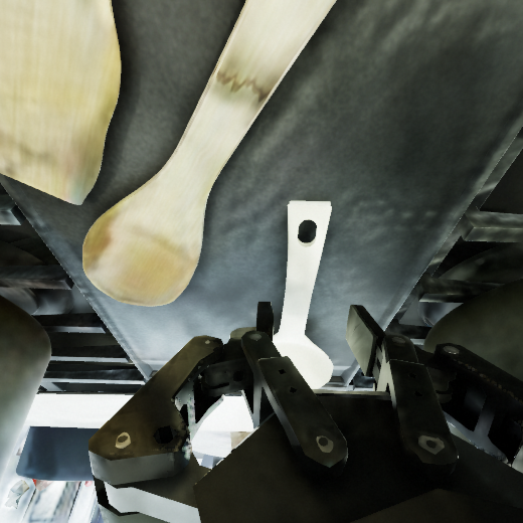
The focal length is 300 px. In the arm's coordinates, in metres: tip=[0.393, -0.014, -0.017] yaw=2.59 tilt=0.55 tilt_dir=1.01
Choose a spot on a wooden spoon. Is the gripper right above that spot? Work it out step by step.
Wooden spoon: pixel (155, 217)
Going straight down, the gripper lands at: (306, 290)
Offset right in the picture ≈ -0.084 m
Offset up in the picture ≈ 0.041 m
Picture right, in the arm's axes = (cos(yaw), sin(yaw)) = (cos(2.59), sin(2.59)) = (-0.852, 0.524)
Picture up, in the arm's axes = (-sin(yaw), cos(yaw)) = (-0.524, -0.852)
Move = offset right · picture right + offset up · picture up = -0.084 · (-0.852, 0.524) + 0.041 · (-0.524, -0.852) = (0.050, -0.079) m
Target = tip + move = (0.393, -0.014) + (0.050, -0.079) = (0.443, -0.093) m
Distance to move = √(0.050² + (-0.079)²) = 0.093 m
Lined up (within 0.02 m)? 0.093 ≥ 0.02, so no
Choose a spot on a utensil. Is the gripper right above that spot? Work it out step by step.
Utensil: pixel (287, 344)
Going straight down, the gripper lands at: (306, 290)
Offset right in the picture ≈ -0.001 m
Offset up in the picture ≈ -0.101 m
Picture right, in the arm's axes = (cos(yaw), sin(yaw)) = (cos(2.59), sin(2.59)) = (-0.852, 0.524)
Picture up, in the arm's axes = (-sin(yaw), cos(yaw)) = (-0.524, -0.852)
Move = offset right · picture right + offset up · picture up = -0.001 · (-0.852, 0.524) + (-0.101) · (-0.524, -0.852) = (0.054, 0.086) m
Target = tip + move = (0.393, -0.014) + (0.054, 0.086) = (0.447, 0.072) m
Distance to move = √(0.054² + 0.086²) = 0.102 m
Lined up (within 0.02 m)? 0.102 ≥ 0.02, so no
